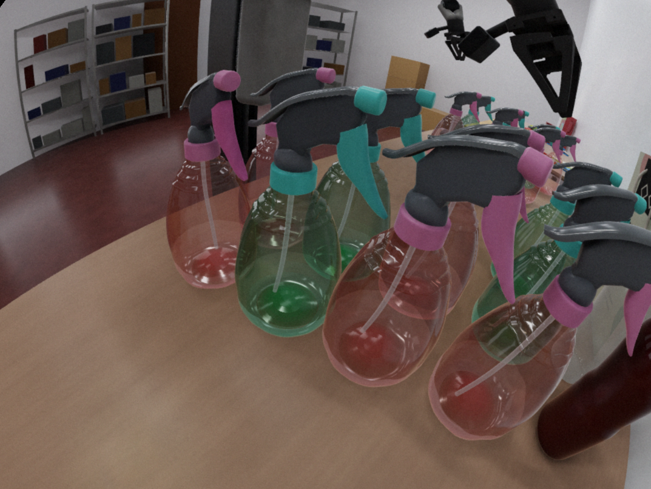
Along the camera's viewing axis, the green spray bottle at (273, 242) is 177 millimeters out.
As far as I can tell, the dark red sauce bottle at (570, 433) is 126 millimeters from the camera.
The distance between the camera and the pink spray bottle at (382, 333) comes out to 157 millimeters.
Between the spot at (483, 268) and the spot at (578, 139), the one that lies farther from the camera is the spot at (578, 139).
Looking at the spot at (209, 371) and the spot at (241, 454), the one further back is the spot at (209, 371).
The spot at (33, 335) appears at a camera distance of 170 millimeters.
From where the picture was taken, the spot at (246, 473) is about 140 millimeters away.
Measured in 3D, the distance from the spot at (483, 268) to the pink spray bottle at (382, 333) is 250 millimeters.
